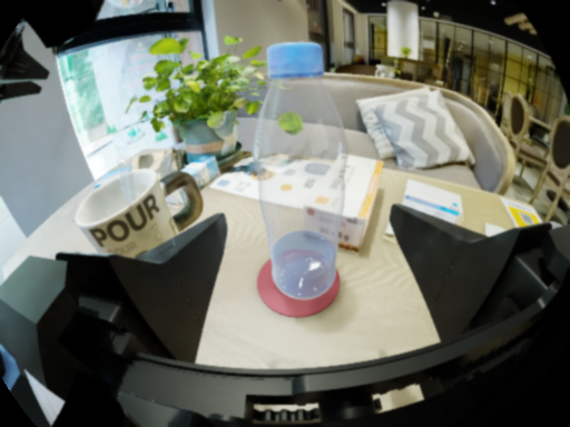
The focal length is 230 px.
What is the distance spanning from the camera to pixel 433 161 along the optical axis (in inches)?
32.80

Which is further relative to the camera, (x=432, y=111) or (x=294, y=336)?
(x=432, y=111)

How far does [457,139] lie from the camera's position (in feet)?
2.590

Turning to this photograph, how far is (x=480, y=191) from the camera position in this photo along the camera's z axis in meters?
0.349

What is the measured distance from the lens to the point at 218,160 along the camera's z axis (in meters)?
0.459

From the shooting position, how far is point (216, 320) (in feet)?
0.669

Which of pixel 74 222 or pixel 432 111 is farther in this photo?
pixel 432 111

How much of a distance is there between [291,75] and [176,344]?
13.2 cm

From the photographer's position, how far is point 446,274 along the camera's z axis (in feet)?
0.222

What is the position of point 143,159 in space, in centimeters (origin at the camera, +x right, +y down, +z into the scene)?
(-35.0, -13.3, 47.1)

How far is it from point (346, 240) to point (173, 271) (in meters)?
0.224

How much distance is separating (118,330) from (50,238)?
573 millimetres

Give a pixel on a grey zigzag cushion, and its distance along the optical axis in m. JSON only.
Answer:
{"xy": [418, 132], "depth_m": 0.844}

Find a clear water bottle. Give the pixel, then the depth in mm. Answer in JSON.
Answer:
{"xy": [300, 222], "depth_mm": 148}

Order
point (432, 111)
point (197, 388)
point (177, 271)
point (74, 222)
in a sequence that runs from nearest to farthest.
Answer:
point (197, 388) < point (177, 271) < point (74, 222) < point (432, 111)

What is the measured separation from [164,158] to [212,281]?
492 millimetres

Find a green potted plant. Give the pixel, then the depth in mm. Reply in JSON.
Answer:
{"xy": [214, 121], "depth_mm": 394}

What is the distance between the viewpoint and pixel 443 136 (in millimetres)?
804

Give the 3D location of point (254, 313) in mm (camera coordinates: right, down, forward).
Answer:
(-31, 100, 211)

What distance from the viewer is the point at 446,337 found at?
64 mm
